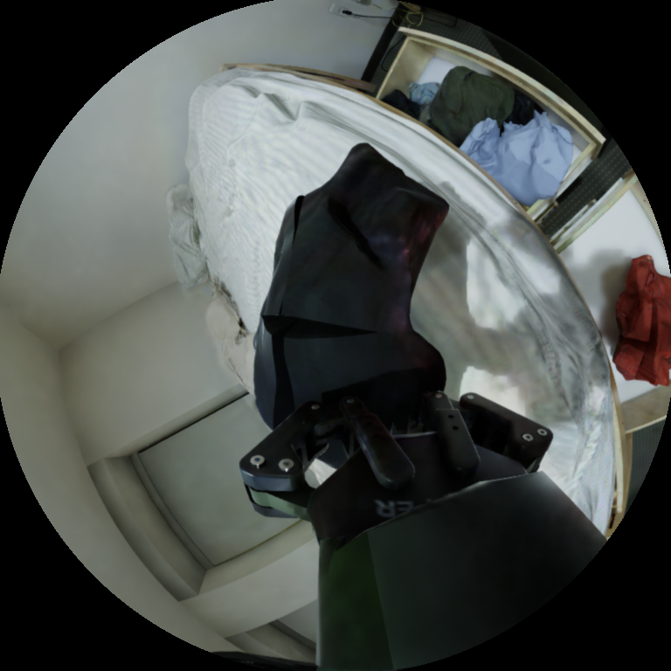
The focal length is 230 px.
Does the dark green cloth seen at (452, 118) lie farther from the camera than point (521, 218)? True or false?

True

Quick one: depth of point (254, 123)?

Roughly 291 mm from the viewpoint.

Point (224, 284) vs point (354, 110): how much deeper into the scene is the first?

That's about 780 mm.

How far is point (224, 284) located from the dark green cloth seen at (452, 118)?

The distance is about 1091 mm.

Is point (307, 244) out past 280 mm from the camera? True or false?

False

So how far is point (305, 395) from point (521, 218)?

Around 263 mm, point to point.

